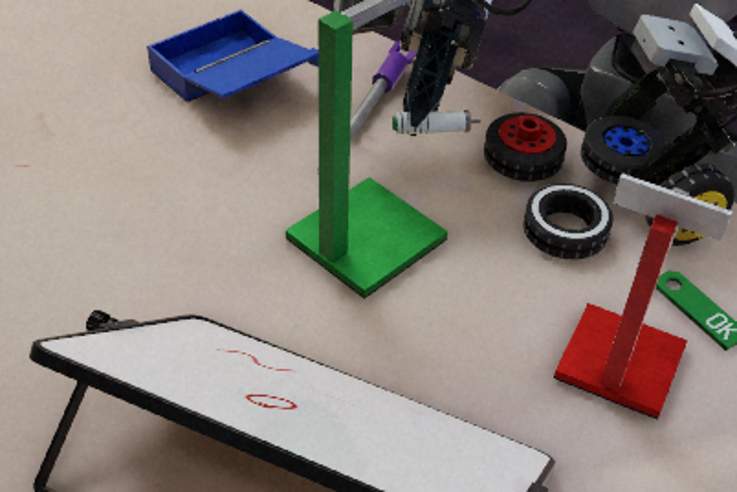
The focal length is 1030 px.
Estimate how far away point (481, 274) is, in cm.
82.2
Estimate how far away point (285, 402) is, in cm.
61.6
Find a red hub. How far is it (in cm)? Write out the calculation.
Pixel: (527, 133)
Opposite edges: (498, 134), (555, 134)
Size in the image = 555 - 498 = 57 px
Actual size ~ 5.0 cm
Depth = focal length * actual size / size in the image = 1030 * 5.0 / 57 = 90.4 cm
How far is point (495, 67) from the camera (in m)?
2.37
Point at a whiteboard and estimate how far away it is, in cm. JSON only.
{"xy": [483, 485], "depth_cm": 59.1}
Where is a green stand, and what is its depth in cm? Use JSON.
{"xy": [345, 228], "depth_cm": 78.7}
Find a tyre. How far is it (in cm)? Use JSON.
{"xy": [607, 166], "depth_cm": 85.8}
